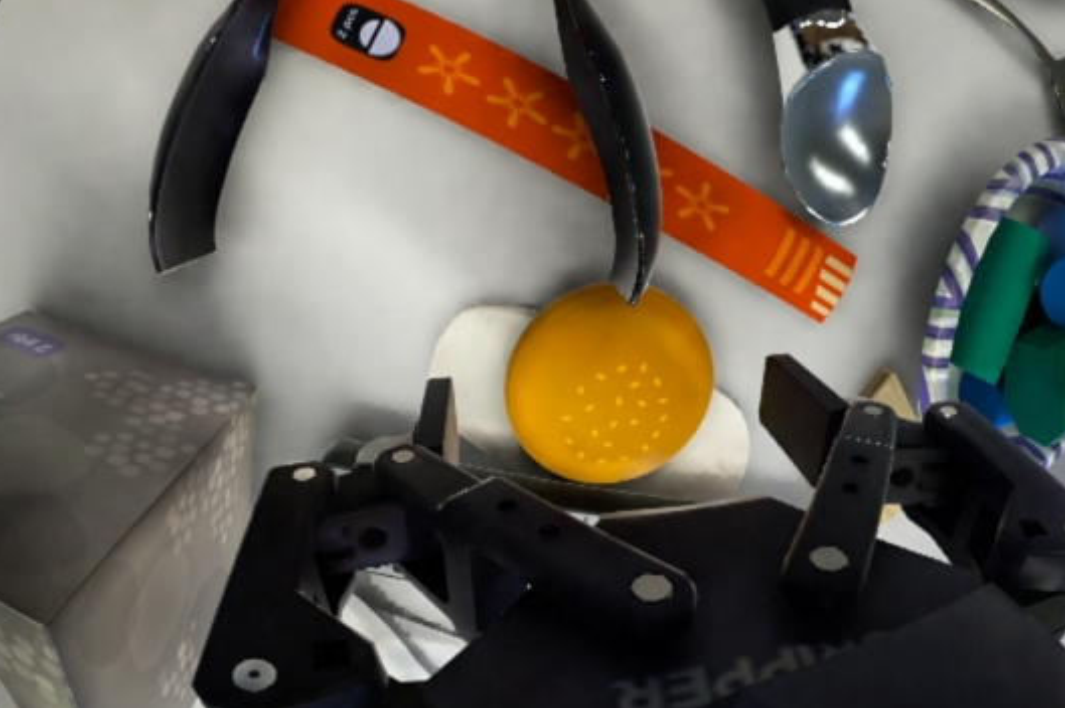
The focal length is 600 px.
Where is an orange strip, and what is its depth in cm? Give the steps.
Pixel: (403, 41)
Edges: (436, 112), (474, 33)
Size in pixels = sqrt((474 - 436)**2 + (112 - 33)**2) = 88 px
Physical size ~ 2.8 cm
Distance from the camera = focal length * physical size / size in pixels = 600 * 2.8 / 88 = 19.1 cm
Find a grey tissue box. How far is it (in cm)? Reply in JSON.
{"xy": [37, 544], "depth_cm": 9.3}
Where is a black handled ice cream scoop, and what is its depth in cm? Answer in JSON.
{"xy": [824, 75], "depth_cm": 16.2}
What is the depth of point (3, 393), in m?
0.140
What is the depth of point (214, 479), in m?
0.168
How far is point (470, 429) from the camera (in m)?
0.205
